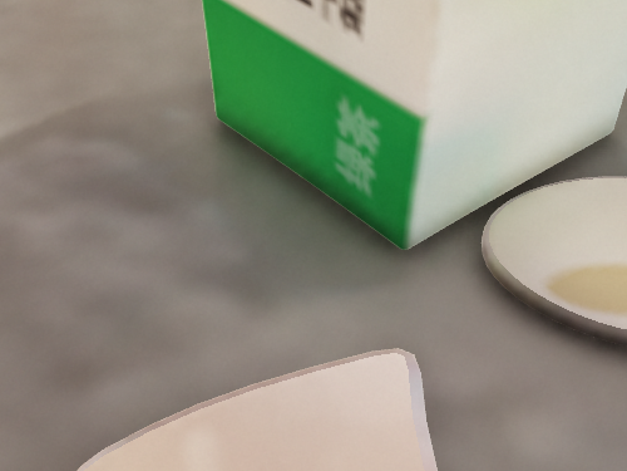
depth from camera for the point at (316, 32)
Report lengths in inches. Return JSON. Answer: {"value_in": 8.0}
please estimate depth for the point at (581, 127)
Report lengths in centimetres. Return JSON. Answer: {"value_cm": 23.7}
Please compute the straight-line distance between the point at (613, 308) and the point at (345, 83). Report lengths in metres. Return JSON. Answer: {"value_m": 0.074}
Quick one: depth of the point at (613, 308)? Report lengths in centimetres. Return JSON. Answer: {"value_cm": 19.6}
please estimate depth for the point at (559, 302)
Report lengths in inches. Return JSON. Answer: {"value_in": 7.8}
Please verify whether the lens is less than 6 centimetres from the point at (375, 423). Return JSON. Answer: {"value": false}
